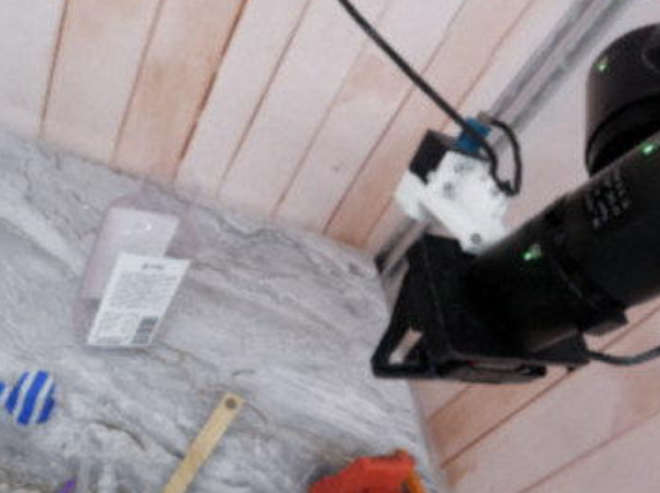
How far should the jaws open to grab the clear plastic bottle near (131, 238) (centimetres)?
Answer:
I'd estimate 6.5 cm.
Depth to the clear plastic bottle near (131, 238), please. [centimetres]
Answer:
35.3 cm, roughly.
